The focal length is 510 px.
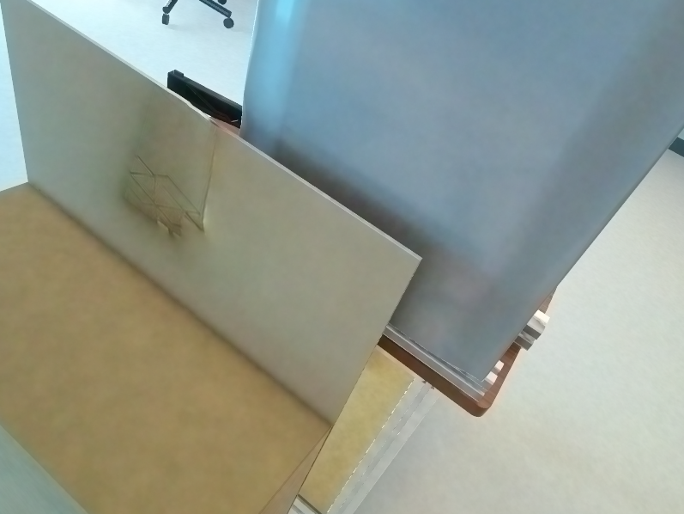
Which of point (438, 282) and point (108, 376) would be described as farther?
point (108, 376)

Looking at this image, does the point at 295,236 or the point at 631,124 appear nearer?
the point at 631,124

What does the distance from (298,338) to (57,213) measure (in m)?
0.461

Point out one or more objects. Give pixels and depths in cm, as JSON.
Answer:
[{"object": "brown box", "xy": [157, 473], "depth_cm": 57.2}]

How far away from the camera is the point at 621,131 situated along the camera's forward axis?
0.372 meters

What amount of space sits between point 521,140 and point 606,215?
3.59 inches

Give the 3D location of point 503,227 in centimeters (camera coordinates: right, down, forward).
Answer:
(14.4, -2.7, 45.1)

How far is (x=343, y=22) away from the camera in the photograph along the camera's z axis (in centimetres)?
45.1

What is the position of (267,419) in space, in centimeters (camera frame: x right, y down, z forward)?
(-9.5, 20.7, 65.4)

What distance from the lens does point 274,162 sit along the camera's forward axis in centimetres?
51.9

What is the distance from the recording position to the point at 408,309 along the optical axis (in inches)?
21.41

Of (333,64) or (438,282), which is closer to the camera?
(333,64)

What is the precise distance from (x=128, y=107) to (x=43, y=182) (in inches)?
11.98

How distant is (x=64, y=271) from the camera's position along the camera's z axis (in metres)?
0.734

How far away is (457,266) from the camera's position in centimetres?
50.2

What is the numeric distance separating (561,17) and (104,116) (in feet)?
1.757

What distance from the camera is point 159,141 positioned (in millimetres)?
606

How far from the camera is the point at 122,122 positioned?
0.630m
